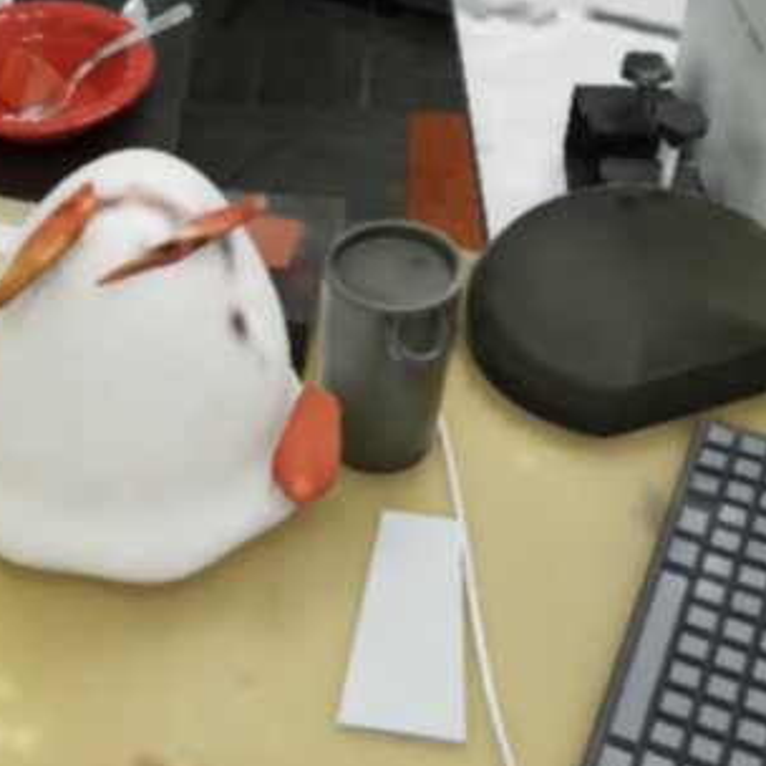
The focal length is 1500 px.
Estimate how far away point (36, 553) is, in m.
0.790
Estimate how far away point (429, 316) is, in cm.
79.6
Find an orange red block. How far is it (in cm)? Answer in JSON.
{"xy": [34, 84], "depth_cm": 117.7}
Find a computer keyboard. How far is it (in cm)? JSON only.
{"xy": [729, 701], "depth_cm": 74.7}
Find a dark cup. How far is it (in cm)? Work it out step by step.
Position in the image: (364, 359)
Edges: (384, 473), (396, 219)
Size in pixels = sqrt((396 - 384)**2 + (473 - 219)**2) = 254 px
Real size ~ 15.0 cm
Distance from the camera = focal length * real size / size in pixels = 1500 * 15.0 / 254 = 88.6 cm
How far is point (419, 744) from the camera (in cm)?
75.6
